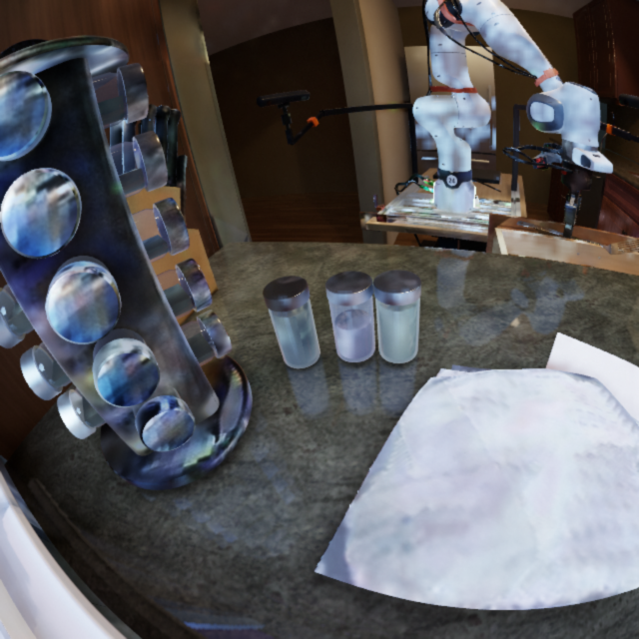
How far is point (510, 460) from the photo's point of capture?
0.614 ft

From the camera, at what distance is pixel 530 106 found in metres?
0.481

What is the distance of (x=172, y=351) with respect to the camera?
0.227 m

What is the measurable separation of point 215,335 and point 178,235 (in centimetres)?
10.0

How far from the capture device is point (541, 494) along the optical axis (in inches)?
6.19

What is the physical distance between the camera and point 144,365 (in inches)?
7.18

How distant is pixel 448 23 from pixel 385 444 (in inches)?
37.19

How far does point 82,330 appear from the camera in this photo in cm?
14.7

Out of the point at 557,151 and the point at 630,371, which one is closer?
the point at 630,371

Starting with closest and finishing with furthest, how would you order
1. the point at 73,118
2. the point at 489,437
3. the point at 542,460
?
the point at 73,118
the point at 542,460
the point at 489,437

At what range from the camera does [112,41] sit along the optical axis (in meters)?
0.108

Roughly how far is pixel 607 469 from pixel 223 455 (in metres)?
0.313

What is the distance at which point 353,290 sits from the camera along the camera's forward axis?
0.282 m

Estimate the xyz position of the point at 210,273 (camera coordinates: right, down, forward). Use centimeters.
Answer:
(-17.2, -7.3, 48.1)

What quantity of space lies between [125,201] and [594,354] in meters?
0.467

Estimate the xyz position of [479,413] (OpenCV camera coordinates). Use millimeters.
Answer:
(132, 78, 234)

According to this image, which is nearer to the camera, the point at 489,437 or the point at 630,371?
the point at 489,437
